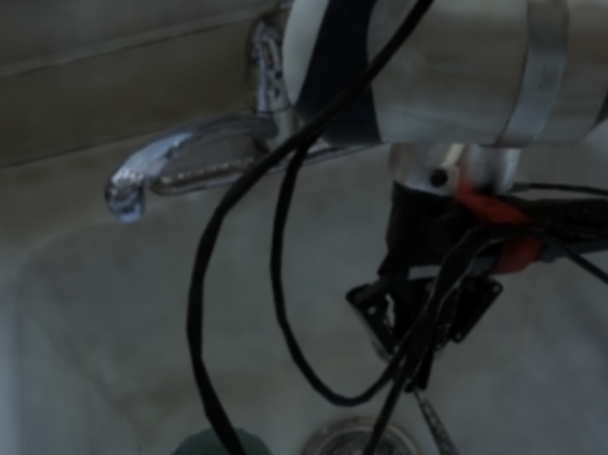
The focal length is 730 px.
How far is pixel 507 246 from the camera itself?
44.1 centimetres

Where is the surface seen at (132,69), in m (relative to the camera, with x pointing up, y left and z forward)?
(0.161, 0.174, 0.747)

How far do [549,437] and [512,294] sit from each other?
0.555 ft

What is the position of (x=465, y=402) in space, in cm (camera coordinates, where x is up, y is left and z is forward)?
(-17.3, -15.8, 72.6)

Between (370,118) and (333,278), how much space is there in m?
0.40

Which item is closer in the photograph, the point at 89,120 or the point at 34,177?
the point at 34,177

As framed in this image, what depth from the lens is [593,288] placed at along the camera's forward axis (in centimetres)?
72.2

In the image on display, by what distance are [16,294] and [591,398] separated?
53.6 cm

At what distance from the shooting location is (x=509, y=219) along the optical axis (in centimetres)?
45.3

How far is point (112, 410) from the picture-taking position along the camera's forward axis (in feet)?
2.37

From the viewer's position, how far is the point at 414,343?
0.38 m

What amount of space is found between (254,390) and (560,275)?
334 mm

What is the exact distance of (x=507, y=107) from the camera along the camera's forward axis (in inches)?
15.07

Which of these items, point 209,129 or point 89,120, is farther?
point 89,120

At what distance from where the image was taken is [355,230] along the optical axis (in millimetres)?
737

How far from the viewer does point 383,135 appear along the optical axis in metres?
0.40

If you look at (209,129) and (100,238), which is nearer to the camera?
(209,129)
